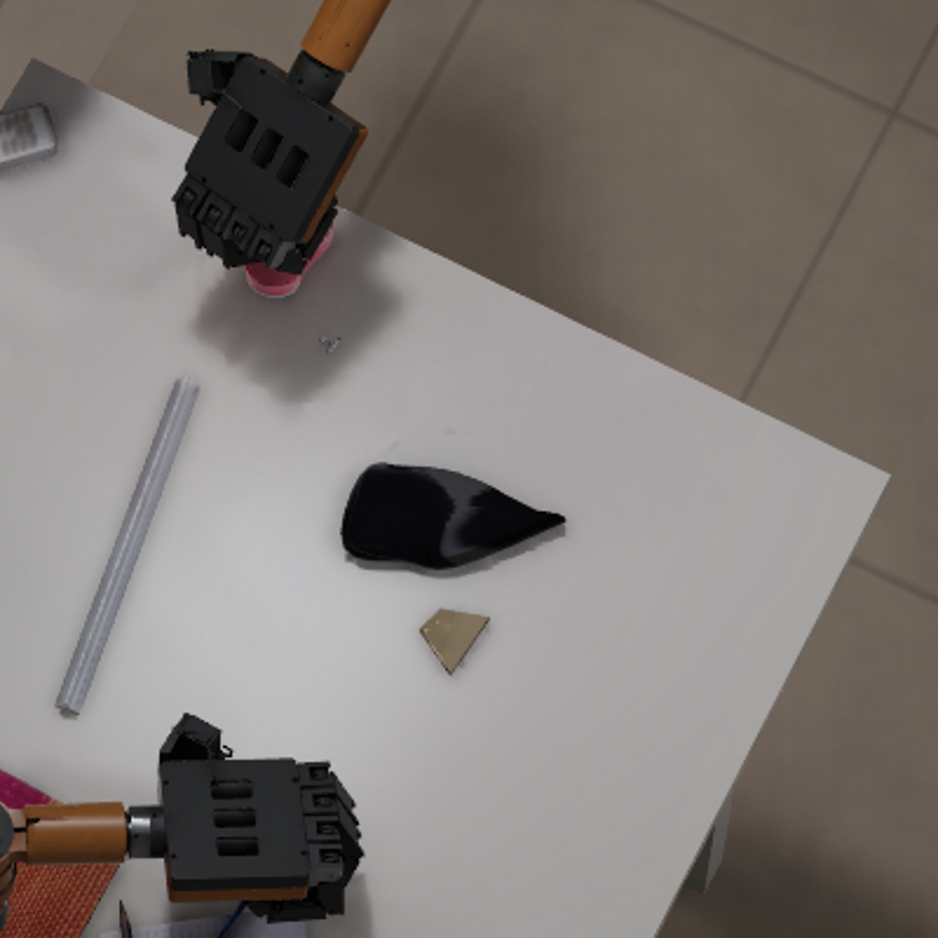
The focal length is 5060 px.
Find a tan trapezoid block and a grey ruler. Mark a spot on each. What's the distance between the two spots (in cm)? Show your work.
Tan trapezoid block: at (453, 643), depth: about 449.7 cm
Grey ruler: at (172, 416), depth: about 456.2 cm
Gap across the image: about 32.5 cm
Depth gap = 456.2 - 449.7 = 6.5 cm
Straight-line distance = sqrt(gap across the image^2 + depth gap^2) = sqrt(32.5^2 + 6.5^2) = 33.1 cm
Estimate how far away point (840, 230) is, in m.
5.740
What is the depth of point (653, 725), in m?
4.480
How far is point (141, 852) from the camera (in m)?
4.250
